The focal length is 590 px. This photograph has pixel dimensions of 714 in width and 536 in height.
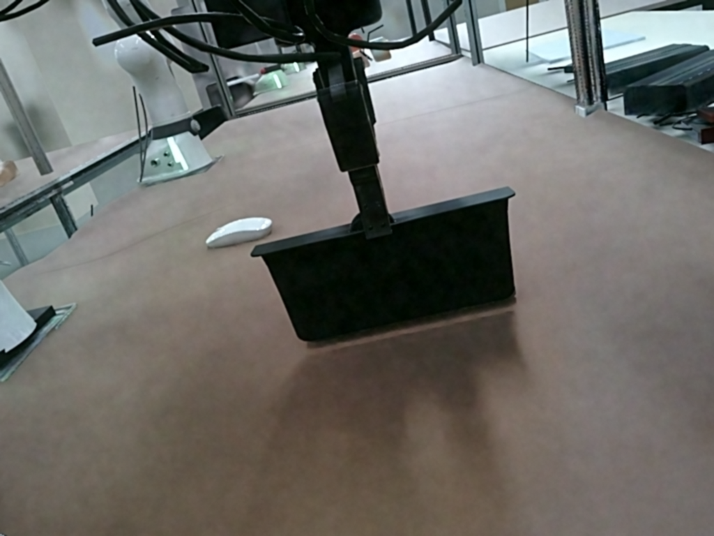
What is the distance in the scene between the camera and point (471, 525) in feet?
1.147

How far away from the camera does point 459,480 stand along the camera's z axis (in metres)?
0.384

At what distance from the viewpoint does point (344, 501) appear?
0.392 meters

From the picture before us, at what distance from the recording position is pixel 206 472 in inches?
17.95

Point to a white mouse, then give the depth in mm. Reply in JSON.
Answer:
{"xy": [225, 234], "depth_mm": 958}

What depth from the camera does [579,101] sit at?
3.810ft

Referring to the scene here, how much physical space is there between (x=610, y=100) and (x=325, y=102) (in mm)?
1037

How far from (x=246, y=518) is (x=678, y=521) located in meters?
0.264

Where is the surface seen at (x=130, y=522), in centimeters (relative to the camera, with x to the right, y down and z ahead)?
(-16.3, 18.3, 42.6)

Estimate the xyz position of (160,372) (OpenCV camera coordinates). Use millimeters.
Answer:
(-209, 111, 625)

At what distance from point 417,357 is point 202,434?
0.197 metres

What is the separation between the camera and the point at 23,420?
1.983ft

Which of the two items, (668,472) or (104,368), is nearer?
(668,472)

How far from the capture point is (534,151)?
102.5 cm

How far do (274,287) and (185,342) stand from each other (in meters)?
0.137

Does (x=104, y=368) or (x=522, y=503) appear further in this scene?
(x=104, y=368)

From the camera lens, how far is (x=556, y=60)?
1828 mm

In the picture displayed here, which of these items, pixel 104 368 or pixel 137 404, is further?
pixel 104 368
